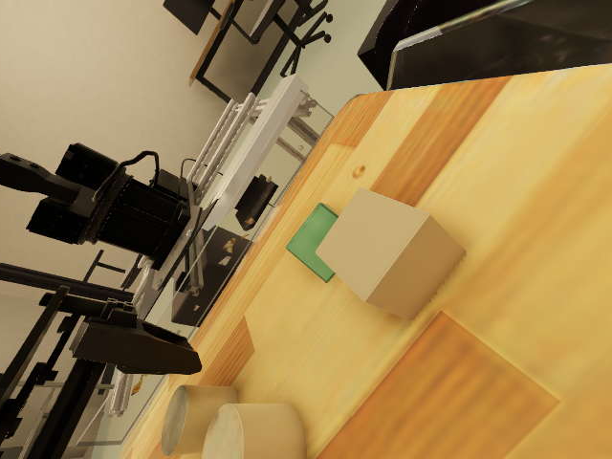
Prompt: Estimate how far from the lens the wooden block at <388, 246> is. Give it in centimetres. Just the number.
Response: 6.8

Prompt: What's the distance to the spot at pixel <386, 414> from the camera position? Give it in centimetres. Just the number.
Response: 7.7

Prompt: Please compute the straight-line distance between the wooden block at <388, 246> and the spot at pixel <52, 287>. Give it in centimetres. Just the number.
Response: 60.0

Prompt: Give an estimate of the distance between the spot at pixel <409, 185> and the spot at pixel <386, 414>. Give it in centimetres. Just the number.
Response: 8.6

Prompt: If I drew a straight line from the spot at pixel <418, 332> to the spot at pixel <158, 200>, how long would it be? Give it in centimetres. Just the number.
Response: 31.1

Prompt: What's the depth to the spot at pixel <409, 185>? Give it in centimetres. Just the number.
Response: 10.7

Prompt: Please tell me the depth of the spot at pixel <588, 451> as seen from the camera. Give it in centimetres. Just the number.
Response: 5.1

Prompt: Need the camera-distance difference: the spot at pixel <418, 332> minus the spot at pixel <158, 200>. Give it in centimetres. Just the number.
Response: -20.3

